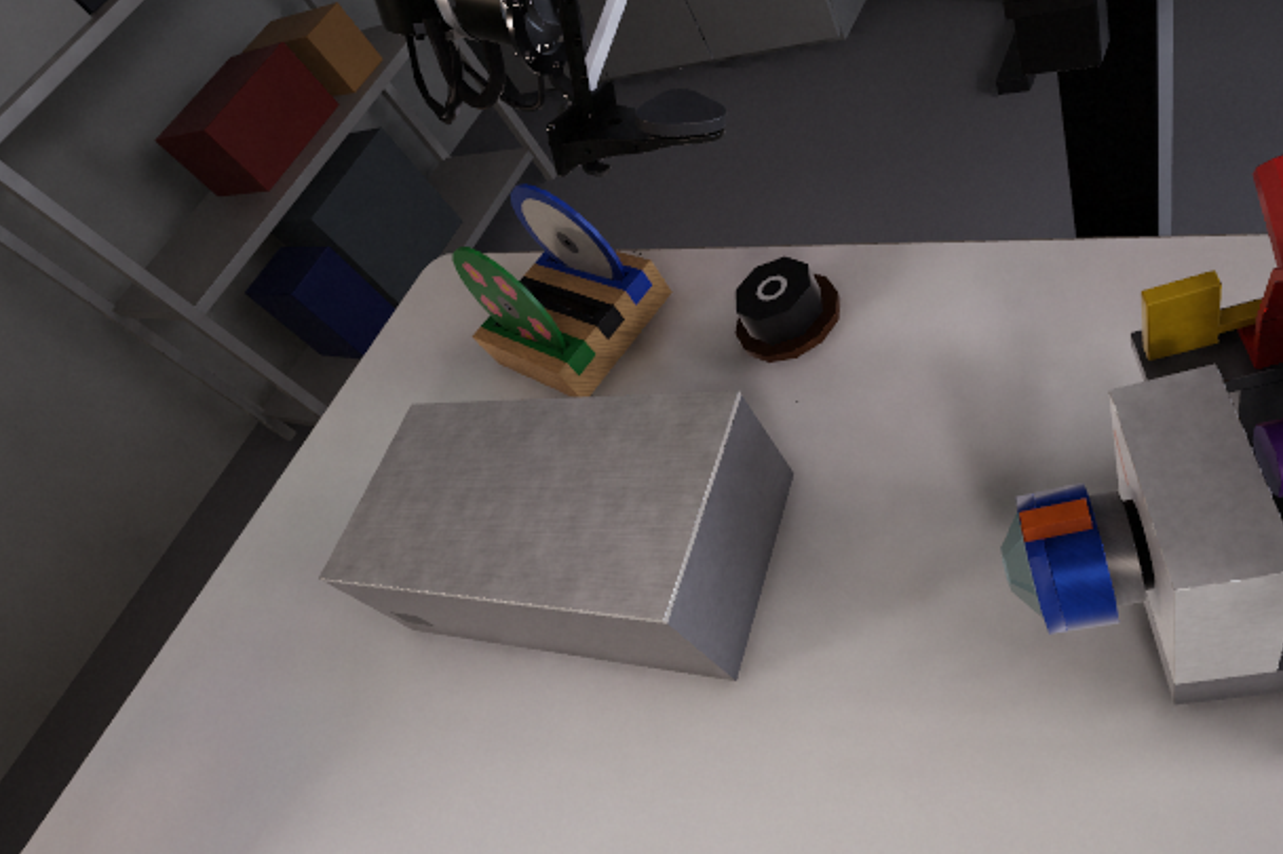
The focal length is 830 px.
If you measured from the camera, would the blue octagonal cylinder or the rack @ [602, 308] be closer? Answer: blue octagonal cylinder
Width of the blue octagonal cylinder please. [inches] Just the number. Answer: 1.7
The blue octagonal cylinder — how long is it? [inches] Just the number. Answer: 2.5
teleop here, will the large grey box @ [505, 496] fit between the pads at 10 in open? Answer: Yep.
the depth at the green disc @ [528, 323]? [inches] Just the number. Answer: 27.6
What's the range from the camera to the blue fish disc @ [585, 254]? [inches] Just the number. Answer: 28.0
